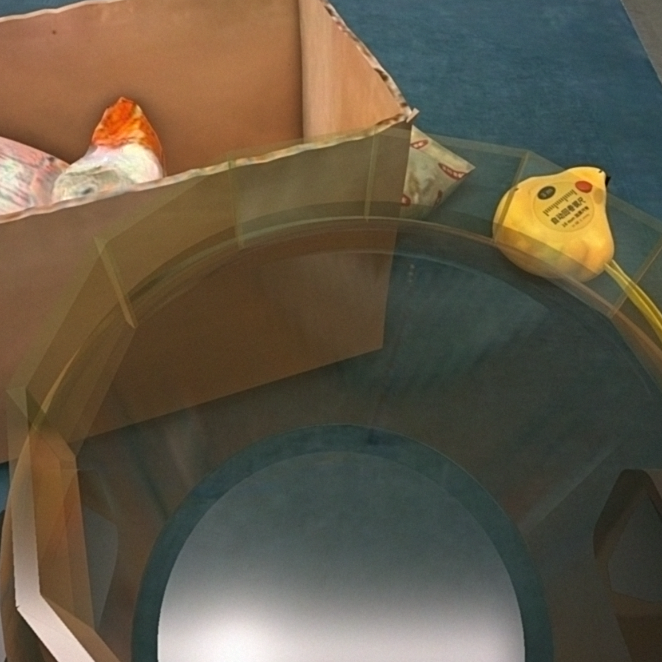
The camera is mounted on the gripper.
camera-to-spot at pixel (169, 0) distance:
29.5 centimeters
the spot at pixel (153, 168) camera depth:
29.2 centimeters
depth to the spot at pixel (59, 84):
30.2 centimeters
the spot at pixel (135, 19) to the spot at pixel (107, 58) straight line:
2.3 centimeters
